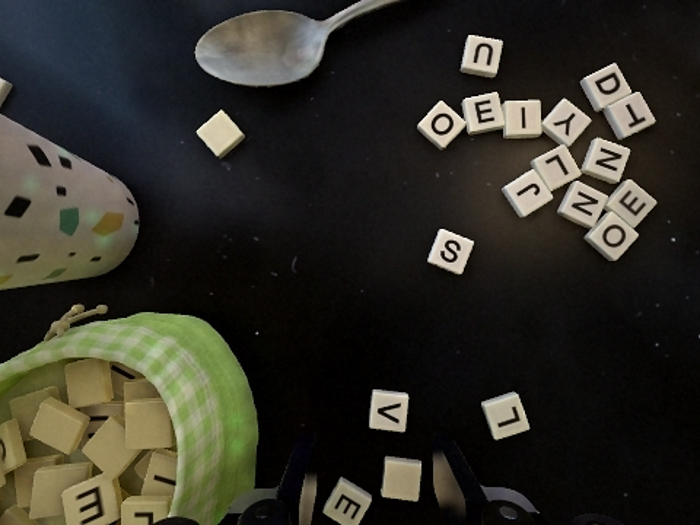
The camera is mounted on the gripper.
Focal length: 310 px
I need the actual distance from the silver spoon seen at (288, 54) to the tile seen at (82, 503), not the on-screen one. 22.6 centimeters
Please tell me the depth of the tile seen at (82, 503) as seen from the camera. 12.7 centimeters
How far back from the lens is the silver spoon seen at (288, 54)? 17.0 centimeters
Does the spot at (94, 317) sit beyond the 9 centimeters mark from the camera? Yes
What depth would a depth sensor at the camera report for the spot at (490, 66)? 16.1 centimeters
